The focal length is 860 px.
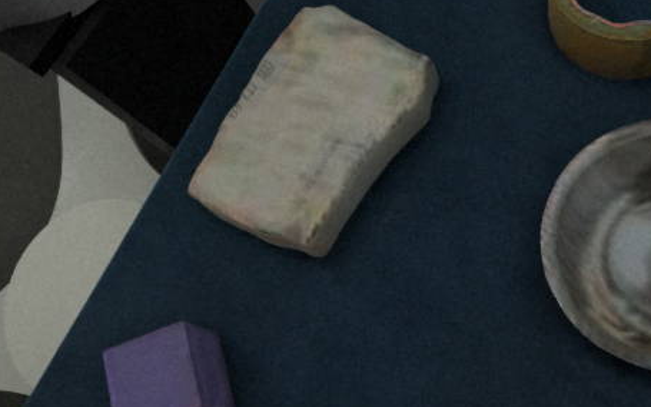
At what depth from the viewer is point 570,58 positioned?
1.672ft

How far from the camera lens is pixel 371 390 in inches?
19.37

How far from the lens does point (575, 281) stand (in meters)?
0.456

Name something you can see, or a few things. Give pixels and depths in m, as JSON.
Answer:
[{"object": "silver metal bowl", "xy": [650, 244], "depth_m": 0.468}, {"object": "purple box", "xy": [166, 361], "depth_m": 0.478}]

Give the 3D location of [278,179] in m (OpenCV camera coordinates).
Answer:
(-0.027, -0.014, 0.503)

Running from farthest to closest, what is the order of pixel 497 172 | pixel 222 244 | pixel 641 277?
pixel 222 244
pixel 497 172
pixel 641 277

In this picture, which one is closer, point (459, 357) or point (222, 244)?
point (459, 357)

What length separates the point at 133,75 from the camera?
0.684 m

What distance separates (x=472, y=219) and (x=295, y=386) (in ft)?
0.466

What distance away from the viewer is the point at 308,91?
0.513 metres

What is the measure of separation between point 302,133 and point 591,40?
17.5 centimetres

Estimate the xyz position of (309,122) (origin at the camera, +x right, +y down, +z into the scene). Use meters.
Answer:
(-0.009, -0.048, 0.507)

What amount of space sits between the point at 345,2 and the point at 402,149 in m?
0.114

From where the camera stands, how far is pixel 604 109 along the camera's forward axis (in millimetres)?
498

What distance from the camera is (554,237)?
0.445 metres

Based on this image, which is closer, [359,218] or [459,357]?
[459,357]

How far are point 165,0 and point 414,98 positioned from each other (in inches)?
10.41

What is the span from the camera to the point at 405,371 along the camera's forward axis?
0.489m
